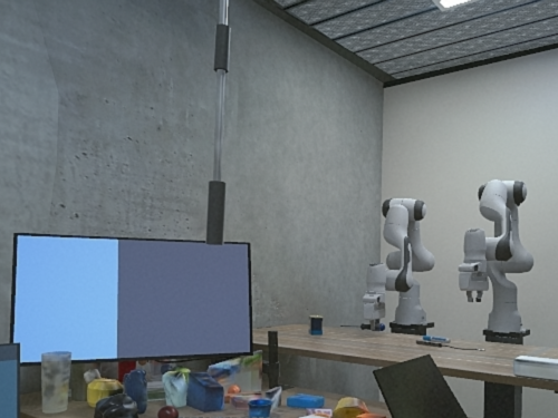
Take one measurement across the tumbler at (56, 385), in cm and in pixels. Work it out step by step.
Physical span ≈ 16.7 cm
Edge pixels: (56, 351), (56, 412)
Span in pixels = 412 − 351 = 61 px
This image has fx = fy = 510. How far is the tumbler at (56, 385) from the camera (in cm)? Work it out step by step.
Distance from the camera = focal length × physical span ÷ span in pixels = 510 × 16.7 ÷ 61 = 139.6 cm
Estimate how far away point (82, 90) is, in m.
1.768
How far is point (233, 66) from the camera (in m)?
2.350
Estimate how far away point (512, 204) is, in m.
2.362
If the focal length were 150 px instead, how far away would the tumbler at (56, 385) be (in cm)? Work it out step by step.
Distance from the camera = focal length × physical span ÷ span in pixels = 150 × 16.7 ÷ 61 = 41.1 cm
